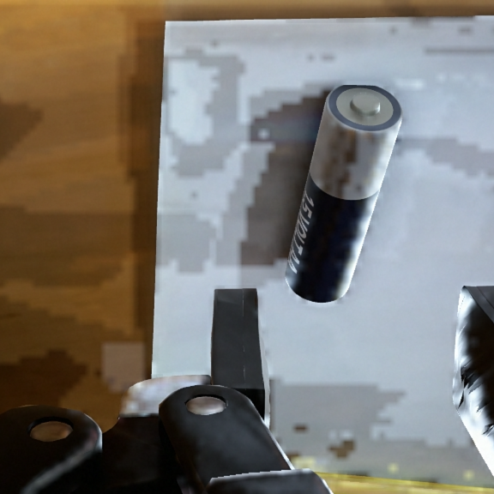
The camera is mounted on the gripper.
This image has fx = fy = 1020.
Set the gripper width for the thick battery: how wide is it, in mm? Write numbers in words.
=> Fourteen millimetres.
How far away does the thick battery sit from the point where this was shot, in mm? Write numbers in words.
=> One hundred eighty-one millimetres.
